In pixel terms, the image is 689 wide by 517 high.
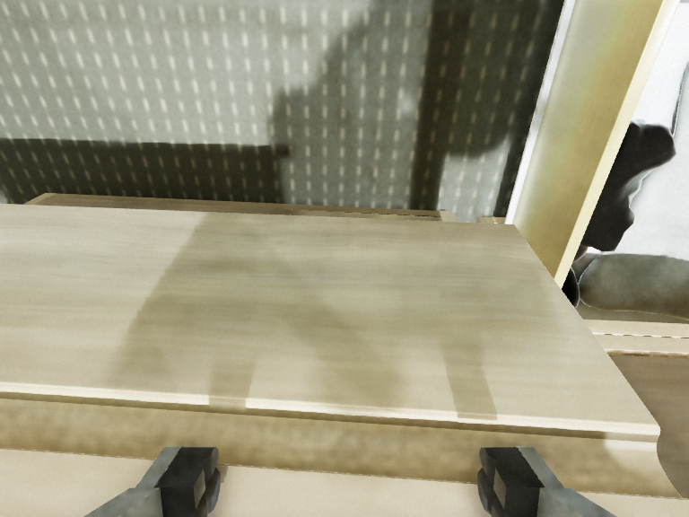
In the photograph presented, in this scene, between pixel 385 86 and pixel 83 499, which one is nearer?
pixel 83 499

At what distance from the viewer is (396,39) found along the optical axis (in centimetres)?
44.3

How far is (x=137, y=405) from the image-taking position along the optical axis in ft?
0.456

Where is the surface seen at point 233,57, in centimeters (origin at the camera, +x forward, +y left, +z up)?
(46.5, 14.3, 25.9)

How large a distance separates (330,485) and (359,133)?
0.467 meters

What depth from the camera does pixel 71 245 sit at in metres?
0.229

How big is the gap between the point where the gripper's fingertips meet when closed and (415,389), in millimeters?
43

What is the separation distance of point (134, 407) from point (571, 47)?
1.569 ft

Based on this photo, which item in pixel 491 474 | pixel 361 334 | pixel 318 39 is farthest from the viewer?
pixel 318 39

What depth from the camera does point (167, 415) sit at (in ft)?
0.455

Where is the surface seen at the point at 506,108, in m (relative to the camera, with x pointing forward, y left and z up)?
(0.477, -0.215, 0.199)

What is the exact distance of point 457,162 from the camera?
1.708 feet

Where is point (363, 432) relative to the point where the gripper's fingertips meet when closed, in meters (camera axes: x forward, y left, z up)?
(0.025, -0.006, -0.003)

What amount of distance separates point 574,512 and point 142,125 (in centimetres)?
61.1

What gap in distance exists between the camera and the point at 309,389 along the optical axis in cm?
14.0

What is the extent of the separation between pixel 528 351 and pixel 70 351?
7.84 inches

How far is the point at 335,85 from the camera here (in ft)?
1.560

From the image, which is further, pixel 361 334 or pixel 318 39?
pixel 318 39

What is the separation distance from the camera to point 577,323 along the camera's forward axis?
0.569 ft

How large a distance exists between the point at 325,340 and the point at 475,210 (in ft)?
1.522

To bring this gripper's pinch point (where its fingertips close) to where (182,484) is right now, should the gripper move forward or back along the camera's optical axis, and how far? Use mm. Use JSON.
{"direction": "back", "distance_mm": 19}

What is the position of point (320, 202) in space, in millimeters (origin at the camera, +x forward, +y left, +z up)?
(568, 38, 89)

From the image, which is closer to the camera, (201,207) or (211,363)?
(211,363)

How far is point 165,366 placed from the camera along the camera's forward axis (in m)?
0.149

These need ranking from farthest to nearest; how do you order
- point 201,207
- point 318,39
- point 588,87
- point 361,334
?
point 201,207, point 318,39, point 588,87, point 361,334

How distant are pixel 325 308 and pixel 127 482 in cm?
10.0

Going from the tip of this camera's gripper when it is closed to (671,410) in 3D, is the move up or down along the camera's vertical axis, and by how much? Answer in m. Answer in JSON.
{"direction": "down", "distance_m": 0.055}
